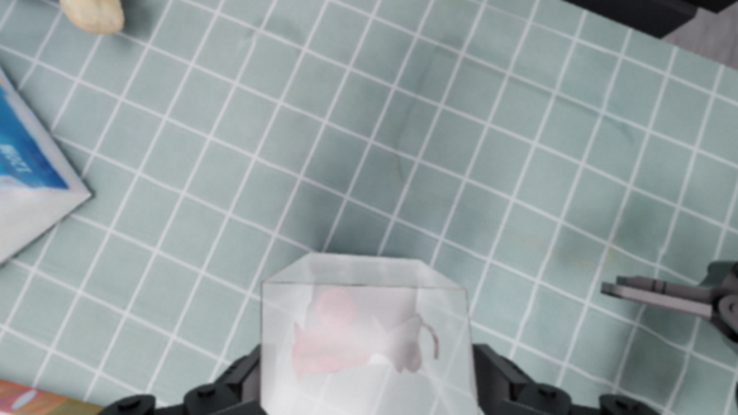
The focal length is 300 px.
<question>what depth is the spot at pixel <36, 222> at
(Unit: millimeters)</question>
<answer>202</answer>
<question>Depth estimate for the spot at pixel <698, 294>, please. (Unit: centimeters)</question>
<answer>15.0</answer>
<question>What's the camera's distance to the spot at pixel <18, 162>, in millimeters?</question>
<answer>189</answer>
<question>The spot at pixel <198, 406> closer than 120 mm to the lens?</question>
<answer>Yes.</answer>
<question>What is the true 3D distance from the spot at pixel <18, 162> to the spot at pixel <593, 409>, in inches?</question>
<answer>12.7</answer>
